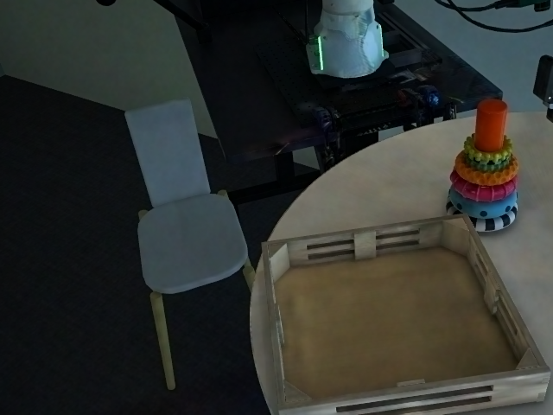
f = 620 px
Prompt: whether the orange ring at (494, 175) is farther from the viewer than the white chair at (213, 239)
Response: no

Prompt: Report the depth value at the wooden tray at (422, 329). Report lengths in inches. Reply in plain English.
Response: 31.4 inches or so.

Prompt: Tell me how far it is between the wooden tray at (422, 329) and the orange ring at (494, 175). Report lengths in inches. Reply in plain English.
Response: Best guess: 9.8 inches.

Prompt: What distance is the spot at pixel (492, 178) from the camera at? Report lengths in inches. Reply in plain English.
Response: It's roughly 34.5 inches from the lens.

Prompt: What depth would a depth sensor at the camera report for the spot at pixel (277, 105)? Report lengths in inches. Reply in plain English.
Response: Around 55.7 inches.

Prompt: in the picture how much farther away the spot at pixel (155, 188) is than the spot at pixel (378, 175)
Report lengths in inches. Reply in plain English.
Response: It's 39.6 inches deeper.

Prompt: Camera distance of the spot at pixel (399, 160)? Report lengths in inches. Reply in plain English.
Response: Approximately 43.6 inches.

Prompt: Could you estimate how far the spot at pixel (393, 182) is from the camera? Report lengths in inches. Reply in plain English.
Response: It's roughly 41.6 inches from the lens.

